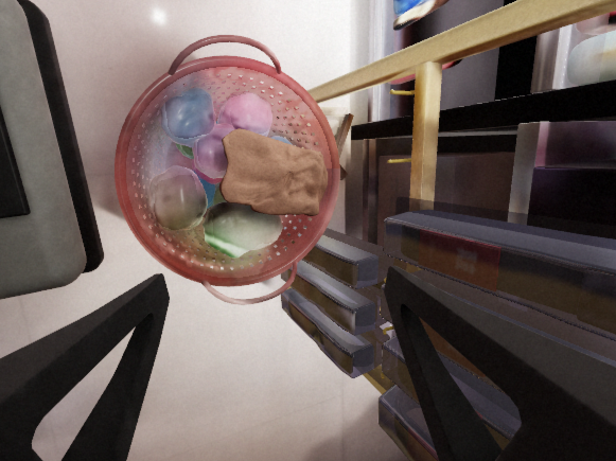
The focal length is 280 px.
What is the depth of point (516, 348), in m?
0.058
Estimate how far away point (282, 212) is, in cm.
43.8
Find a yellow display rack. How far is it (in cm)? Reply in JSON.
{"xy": [541, 9], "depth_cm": 22.9}
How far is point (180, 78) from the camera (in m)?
0.383
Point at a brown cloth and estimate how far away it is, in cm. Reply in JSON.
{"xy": [261, 169], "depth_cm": 40.4}
